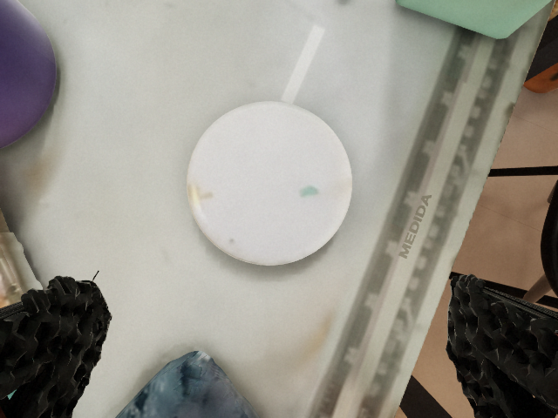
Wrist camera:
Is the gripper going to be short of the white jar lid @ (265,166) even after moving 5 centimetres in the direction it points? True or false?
true
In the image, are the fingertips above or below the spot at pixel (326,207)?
below
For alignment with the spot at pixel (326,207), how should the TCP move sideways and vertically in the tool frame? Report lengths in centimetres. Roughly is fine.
right 2 centimetres; up 0 centimetres
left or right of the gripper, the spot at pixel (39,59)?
left
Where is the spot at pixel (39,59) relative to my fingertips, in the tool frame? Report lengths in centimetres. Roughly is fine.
left 10 centimetres; up 6 centimetres; forward 9 centimetres
